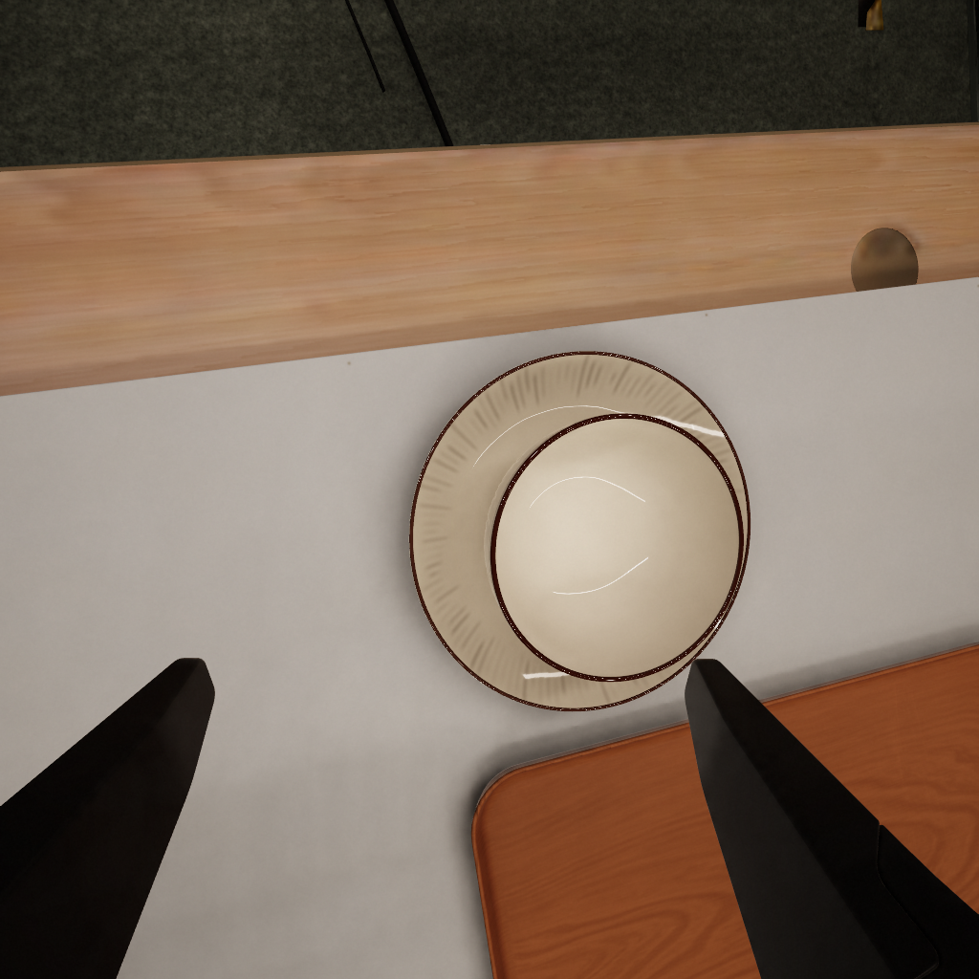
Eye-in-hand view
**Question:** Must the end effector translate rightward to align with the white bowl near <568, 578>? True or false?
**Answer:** true

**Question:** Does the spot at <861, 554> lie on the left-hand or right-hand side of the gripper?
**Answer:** right

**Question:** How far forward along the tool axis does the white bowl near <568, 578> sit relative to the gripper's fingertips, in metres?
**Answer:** 0.167 m

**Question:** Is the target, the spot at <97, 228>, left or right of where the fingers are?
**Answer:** left

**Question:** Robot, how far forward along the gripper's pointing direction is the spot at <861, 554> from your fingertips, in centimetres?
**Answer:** 22.1 cm

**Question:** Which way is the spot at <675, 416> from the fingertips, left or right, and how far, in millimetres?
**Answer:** 105 mm to the right

